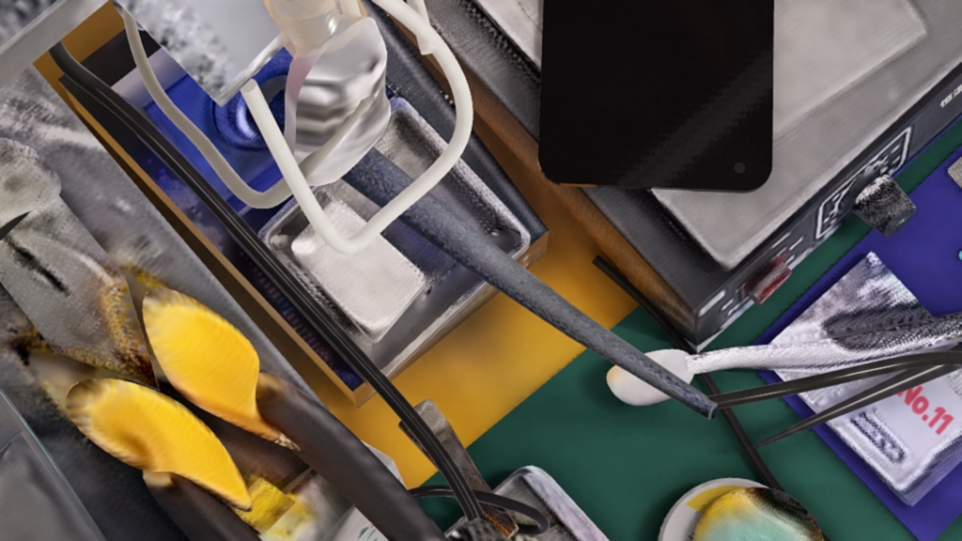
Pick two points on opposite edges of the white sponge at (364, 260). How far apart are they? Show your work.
Actual size ≈ 2.5 cm
Opposite edges: (330, 297), (385, 239)
Size in pixels = √((385 − 330)² + (297 − 239)²) = 80 px
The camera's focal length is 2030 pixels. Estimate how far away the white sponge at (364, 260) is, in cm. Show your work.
Depth = focal length × actual size / size in pixels = 2030 × 2.5 / 80 = 63.4 cm
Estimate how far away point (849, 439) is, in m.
0.671
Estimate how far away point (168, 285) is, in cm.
55.4
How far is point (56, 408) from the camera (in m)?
0.546
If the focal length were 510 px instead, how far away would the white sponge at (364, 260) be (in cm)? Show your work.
Depth = focal length × actual size / size in pixels = 510 × 2.5 / 80 = 15.9 cm
